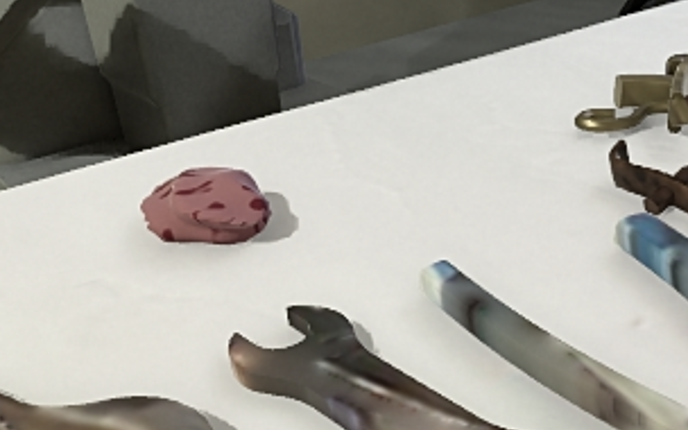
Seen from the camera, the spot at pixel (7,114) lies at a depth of 43.8 inches.
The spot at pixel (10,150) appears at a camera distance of 44.5 inches.
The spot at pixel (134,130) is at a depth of 45.1 inches.
